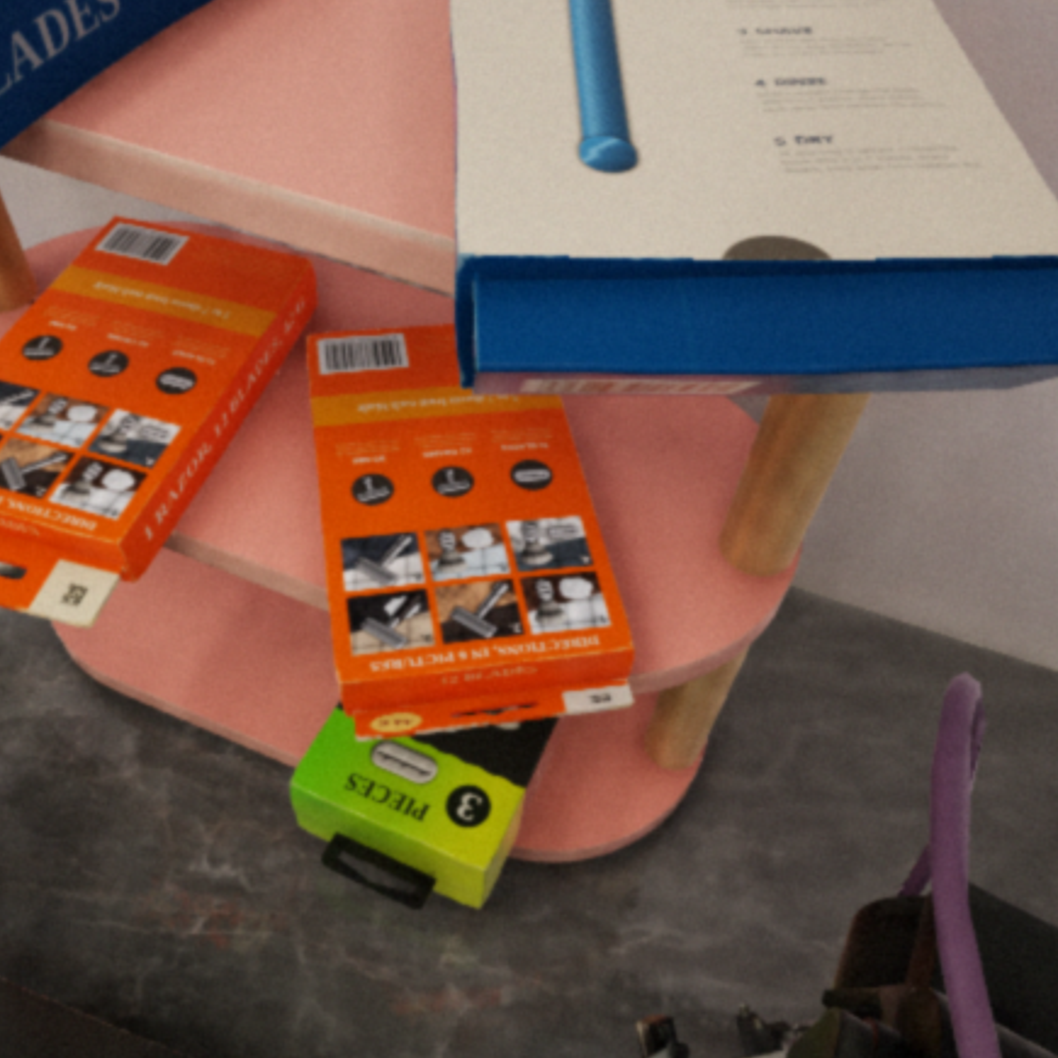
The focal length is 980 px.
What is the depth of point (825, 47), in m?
0.216
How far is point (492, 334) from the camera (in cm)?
16.8
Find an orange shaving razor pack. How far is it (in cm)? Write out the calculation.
Pixel: (509, 575)
Edge pixels: (323, 539), (593, 505)
Size in pixels = sqrt((593 - 323)^2 + (539 - 505)^2) = 272 px
Physical size ≈ 10.0 cm
Distance from the camera = focal length * physical size / size in pixels = 980 * 10.0 / 272 = 36.0 cm
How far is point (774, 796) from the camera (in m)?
0.539
